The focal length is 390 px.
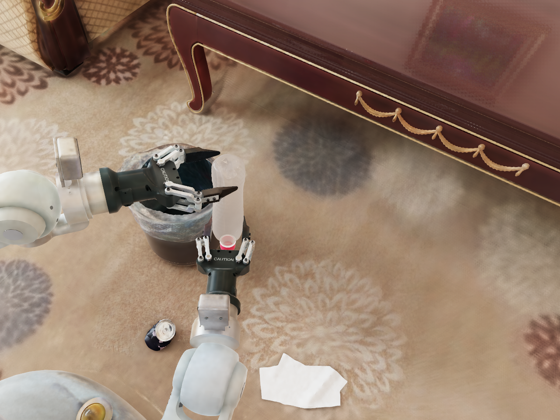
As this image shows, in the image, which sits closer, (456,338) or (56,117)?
(456,338)

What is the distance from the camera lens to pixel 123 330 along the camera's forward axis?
1.04 meters

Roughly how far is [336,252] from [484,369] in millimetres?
514

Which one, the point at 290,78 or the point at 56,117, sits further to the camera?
the point at 56,117

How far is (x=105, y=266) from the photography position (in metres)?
1.12

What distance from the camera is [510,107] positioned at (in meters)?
0.87

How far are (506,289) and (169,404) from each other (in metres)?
1.08

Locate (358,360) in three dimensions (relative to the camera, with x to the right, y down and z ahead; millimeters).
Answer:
(213, 406, 1054)

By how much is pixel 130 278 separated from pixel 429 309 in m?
0.87

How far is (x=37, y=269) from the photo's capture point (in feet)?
3.60

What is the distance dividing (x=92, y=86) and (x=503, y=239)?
5.129 ft

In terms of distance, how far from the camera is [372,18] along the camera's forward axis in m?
0.99

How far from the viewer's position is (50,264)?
3.638 ft

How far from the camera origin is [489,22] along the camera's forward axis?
1.04 metres

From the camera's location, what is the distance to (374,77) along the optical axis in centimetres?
98.8

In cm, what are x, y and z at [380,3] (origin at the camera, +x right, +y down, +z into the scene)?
(26.5, -54.5, 103.3)

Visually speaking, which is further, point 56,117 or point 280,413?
point 56,117
